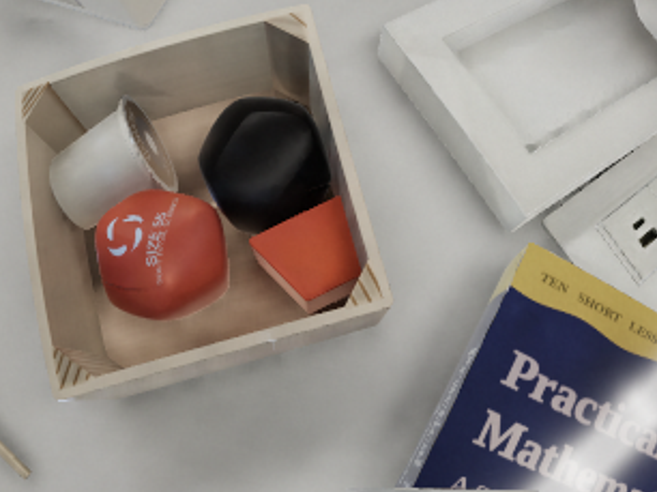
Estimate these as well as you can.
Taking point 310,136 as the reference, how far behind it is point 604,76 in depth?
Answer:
5.8 cm.
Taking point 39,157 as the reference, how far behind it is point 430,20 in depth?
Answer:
3.7 cm.
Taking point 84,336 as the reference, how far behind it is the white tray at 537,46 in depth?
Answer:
5.2 cm.
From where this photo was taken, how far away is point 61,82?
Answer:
23.0 cm.
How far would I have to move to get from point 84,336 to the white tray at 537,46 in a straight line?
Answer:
26.4 cm.
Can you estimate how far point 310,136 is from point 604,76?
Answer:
17.3 cm.
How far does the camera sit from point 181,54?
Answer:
24.0 cm.
